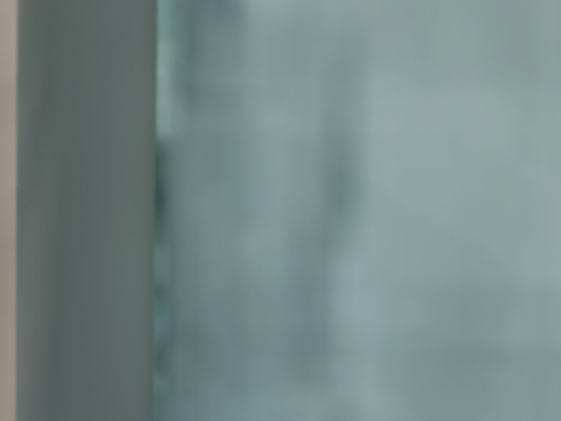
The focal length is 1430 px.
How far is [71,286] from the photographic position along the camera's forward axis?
0.269ft

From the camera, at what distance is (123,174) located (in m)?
0.092

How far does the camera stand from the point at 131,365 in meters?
0.095

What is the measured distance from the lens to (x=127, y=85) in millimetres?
92

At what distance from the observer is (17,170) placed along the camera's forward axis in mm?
72

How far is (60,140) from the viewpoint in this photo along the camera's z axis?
7.9cm

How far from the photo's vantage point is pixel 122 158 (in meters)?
0.091

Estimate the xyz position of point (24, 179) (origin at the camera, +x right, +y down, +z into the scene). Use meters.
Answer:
(-0.013, -0.002, 0.073)

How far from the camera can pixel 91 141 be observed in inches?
3.33

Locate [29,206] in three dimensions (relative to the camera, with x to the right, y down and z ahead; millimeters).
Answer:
(-13, 0, 74)

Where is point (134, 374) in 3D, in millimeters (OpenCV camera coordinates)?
(-10, 11, 96)

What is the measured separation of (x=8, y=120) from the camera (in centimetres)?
7.2
